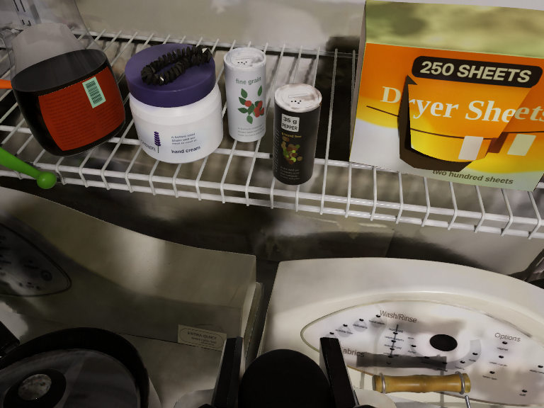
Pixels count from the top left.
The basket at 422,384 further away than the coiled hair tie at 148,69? Yes.
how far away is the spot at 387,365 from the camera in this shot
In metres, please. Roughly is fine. 0.57 m.
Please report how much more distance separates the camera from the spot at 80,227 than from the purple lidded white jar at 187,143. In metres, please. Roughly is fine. 0.22 m.
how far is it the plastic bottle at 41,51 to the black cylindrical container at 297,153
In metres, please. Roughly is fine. 0.24 m.
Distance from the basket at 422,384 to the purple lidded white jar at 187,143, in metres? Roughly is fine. 0.37 m.
